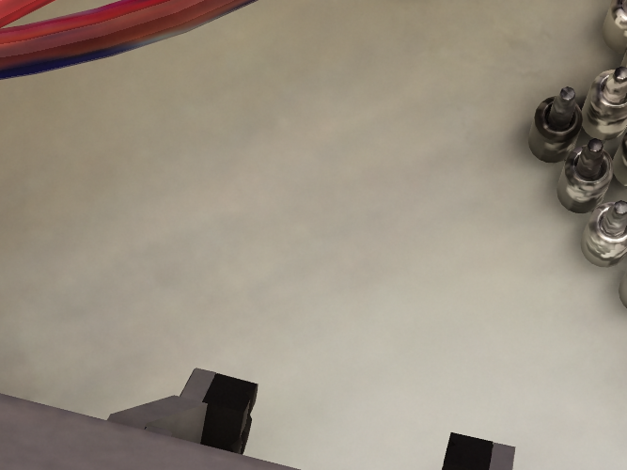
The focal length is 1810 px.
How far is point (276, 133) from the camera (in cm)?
54.6
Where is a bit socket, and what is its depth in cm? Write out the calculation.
Position in the image: (580, 195)
Edges: (563, 168), (609, 183)
Size in the image = √((609 - 563)² + (183 - 168)²) = 48 px
Actual size ≈ 1.4 cm
Depth = focal length × actual size / size in the image = 1810 × 1.4 / 48 = 52.8 cm
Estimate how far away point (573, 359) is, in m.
0.52
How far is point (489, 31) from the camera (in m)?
0.55
